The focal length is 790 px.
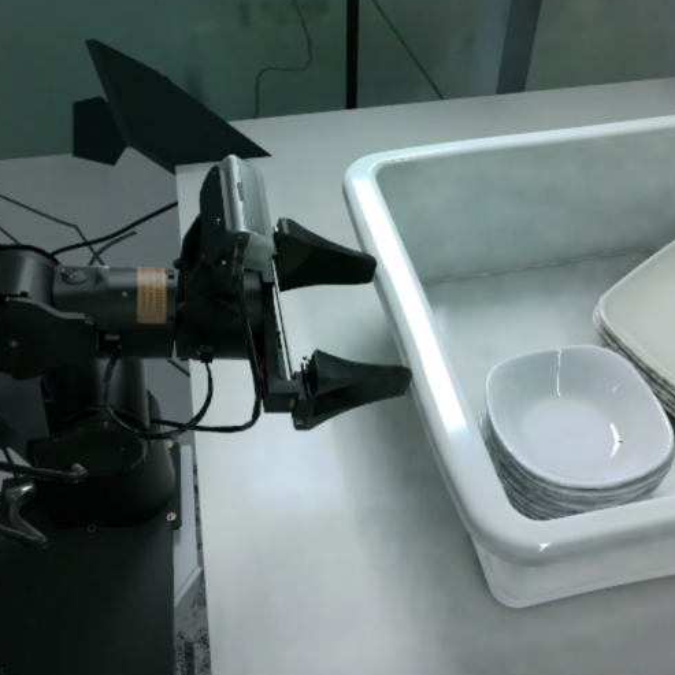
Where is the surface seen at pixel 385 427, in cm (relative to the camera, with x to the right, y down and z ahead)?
(4.1, 7.8, 68.0)

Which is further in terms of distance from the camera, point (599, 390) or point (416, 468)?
point (416, 468)

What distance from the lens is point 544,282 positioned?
31.18 inches

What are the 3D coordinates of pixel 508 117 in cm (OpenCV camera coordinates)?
(22.0, -28.3, 101.3)

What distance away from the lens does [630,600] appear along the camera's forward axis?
0.575 metres

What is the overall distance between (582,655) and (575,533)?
0.154 metres

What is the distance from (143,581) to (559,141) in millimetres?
514

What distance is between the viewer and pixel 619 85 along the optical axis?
106.7 cm

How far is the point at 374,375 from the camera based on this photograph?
1.571 feet

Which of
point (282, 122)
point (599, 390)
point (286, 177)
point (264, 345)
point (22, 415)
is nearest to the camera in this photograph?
point (264, 345)

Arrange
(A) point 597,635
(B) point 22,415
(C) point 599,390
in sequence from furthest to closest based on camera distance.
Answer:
(C) point 599,390, (A) point 597,635, (B) point 22,415

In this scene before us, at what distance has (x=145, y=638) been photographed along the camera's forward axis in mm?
546

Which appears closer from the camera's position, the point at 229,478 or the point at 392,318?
the point at 392,318

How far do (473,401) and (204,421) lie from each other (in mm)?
234

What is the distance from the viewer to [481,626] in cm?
56.2

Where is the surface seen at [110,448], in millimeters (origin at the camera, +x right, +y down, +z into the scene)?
(-146, 71, 510)

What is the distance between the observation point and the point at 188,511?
0.629m

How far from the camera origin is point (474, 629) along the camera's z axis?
56.1 cm

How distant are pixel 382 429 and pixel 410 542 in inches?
4.26

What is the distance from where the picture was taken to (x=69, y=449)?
0.500 metres

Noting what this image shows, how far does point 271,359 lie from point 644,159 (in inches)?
18.52

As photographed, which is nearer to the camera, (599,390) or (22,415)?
(22,415)

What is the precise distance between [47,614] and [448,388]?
1.060ft
